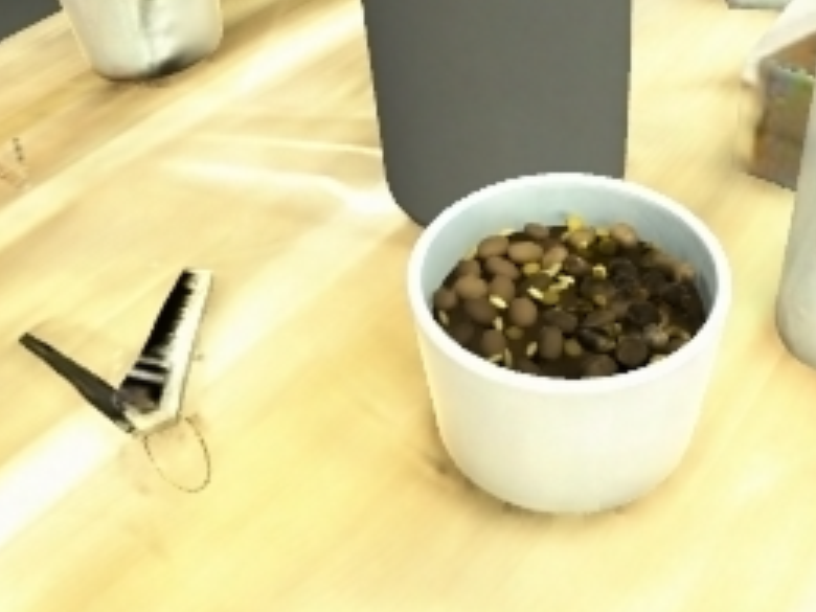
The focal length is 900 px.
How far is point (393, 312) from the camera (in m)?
0.297
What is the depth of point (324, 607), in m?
0.214
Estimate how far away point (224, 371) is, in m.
0.285
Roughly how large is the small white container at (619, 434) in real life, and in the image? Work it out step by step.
Physical size ≈ 9.4 cm
Edge pixels: (569, 172), (569, 514)
Size in the image = 514 - 172 = 342 px
